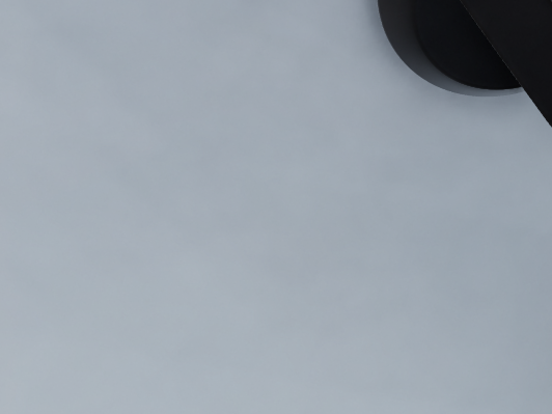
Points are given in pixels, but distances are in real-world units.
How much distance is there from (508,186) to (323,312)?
0.274ft

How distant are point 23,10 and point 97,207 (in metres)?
0.077

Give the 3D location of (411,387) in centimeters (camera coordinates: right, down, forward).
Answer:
(5.4, 7.2, 46.4)

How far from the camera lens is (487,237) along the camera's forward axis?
1.398ft

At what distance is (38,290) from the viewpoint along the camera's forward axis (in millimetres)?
429

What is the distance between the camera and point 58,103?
388mm

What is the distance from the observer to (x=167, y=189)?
0.408 meters

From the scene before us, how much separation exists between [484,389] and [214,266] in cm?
12.3

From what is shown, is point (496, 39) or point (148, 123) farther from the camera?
point (148, 123)

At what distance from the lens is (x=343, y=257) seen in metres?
0.428

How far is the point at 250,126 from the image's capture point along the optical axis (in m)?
0.396

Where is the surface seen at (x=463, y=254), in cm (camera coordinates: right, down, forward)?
(6.8, 1.8, 43.0)

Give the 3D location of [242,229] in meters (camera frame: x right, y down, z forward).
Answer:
(-0.012, 0.008, 0.419)

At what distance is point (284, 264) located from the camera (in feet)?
1.405

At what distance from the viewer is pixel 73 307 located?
0.434 m

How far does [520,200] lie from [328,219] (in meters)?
0.068

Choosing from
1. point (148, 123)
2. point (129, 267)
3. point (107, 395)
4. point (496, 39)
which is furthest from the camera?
point (107, 395)

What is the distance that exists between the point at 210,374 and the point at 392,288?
80 mm

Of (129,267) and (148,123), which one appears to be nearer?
(148,123)

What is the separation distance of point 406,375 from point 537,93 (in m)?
0.162

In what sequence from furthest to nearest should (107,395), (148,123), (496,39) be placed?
1. (107,395)
2. (148,123)
3. (496,39)

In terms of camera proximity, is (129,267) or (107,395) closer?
(129,267)

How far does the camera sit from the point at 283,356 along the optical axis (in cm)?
45.2
